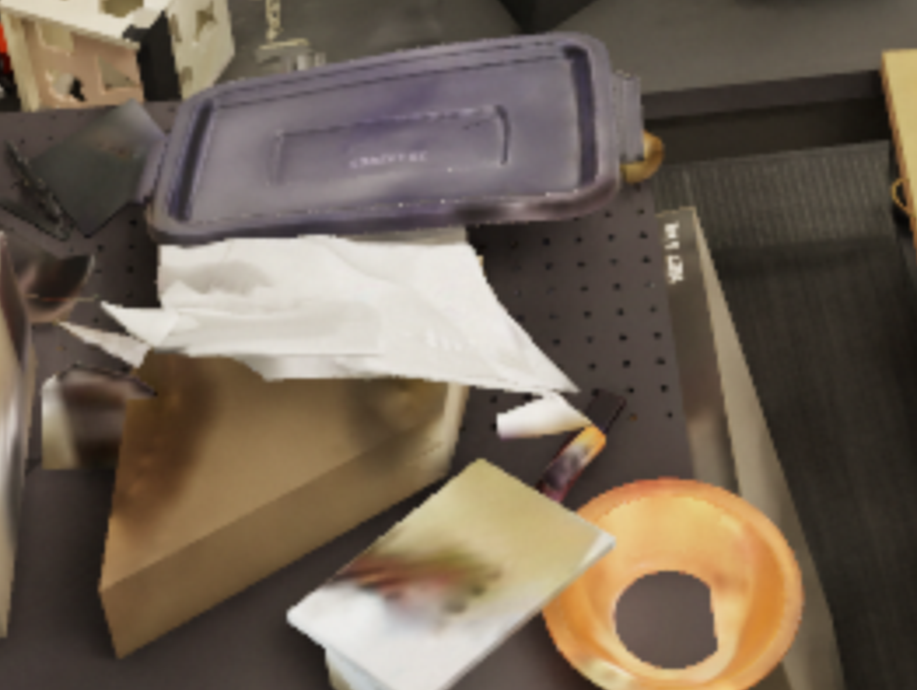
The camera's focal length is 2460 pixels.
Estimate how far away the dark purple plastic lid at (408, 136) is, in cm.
195.6
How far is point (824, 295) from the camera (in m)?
2.943
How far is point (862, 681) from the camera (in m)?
2.564
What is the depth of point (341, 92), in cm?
204.0
